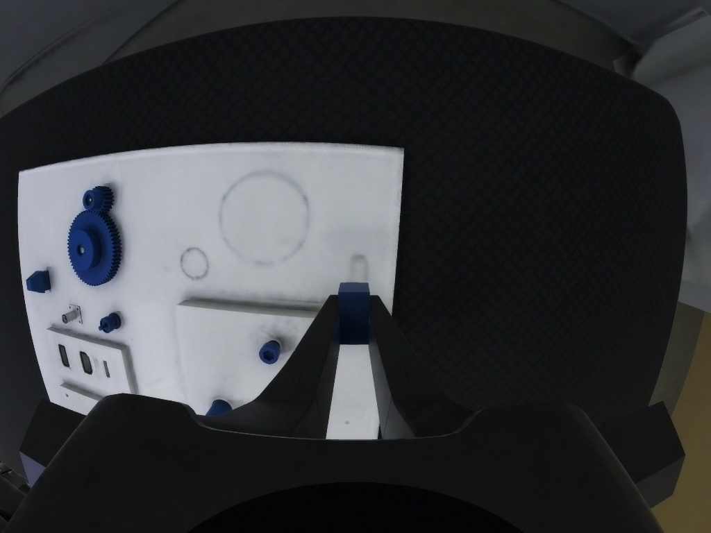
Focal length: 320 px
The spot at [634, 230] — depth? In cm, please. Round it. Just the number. 21
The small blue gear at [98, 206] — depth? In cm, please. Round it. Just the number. 19
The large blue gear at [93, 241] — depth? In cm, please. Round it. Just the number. 19
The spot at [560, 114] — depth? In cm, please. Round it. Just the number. 20
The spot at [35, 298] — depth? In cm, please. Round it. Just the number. 21
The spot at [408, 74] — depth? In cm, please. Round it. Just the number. 19
